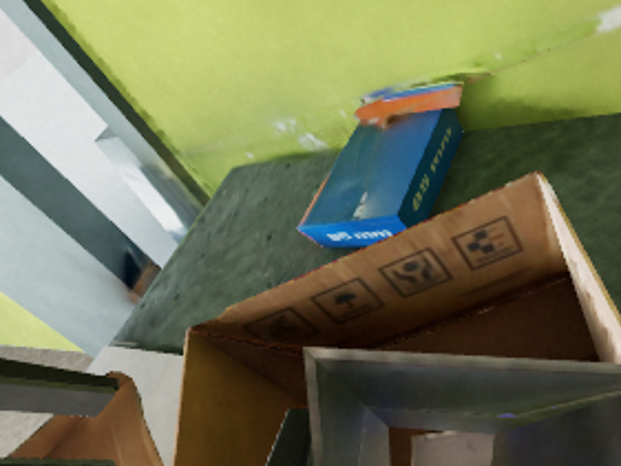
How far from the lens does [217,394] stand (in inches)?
17.45

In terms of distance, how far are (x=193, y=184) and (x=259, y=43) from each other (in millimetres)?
416

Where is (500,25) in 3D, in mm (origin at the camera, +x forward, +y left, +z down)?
(711, -235, -256)

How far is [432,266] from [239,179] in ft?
2.342

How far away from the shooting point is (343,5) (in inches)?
30.99

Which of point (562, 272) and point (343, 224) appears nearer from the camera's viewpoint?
point (562, 272)

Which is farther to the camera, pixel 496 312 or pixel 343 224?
pixel 343 224

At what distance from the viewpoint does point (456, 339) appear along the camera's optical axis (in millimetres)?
485

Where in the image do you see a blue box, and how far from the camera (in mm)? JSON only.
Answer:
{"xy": [376, 182], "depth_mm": 767}

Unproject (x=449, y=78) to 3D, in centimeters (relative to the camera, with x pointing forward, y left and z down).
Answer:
(80.1, -19.2, -21.3)

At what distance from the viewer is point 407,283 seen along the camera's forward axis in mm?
433

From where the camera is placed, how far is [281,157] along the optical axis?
107.5cm

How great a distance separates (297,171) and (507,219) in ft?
2.127

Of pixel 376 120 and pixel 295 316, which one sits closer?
pixel 295 316

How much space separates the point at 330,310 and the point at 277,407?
0.116 m

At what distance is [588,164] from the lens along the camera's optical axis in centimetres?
68.7

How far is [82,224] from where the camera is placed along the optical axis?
64.67 inches

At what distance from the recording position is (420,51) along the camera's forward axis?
0.789m
